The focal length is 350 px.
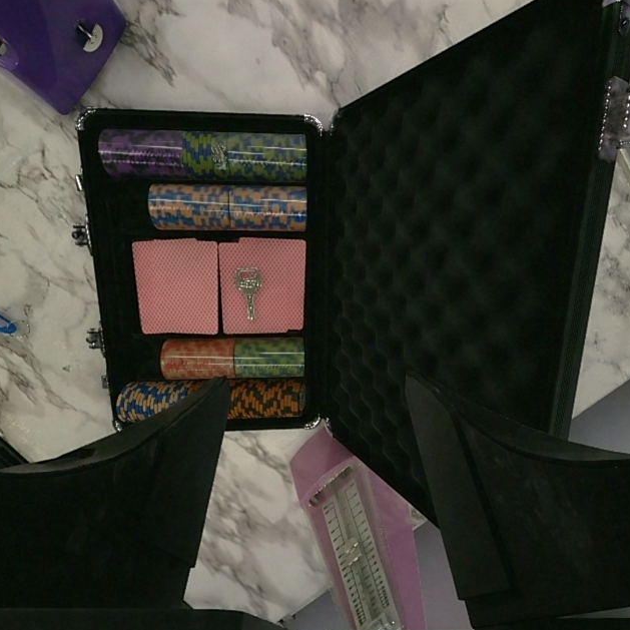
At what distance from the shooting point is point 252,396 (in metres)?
0.348

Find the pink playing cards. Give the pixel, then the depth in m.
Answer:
(197,309), 0.340 m

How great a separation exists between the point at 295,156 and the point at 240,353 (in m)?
0.183

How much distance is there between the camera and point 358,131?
280mm

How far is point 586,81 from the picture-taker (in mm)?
149

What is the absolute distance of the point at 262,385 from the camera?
0.355m

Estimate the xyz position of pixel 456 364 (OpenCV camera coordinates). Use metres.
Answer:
(0.087, 0.030, 0.219)

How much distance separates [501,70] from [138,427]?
0.733 ft

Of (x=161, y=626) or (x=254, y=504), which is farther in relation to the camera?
(x=254, y=504)

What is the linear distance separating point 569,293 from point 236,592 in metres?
0.511

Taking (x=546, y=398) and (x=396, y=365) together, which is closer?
(x=546, y=398)

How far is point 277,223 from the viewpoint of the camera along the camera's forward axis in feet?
1.043

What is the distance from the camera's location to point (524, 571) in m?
0.068

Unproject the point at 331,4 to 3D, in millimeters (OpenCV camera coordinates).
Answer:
(15, -283, 324)

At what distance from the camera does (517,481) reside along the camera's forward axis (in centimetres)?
6.9

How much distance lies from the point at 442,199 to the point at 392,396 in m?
0.148

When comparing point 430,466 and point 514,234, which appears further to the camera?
point 514,234

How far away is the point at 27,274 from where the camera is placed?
35.1cm
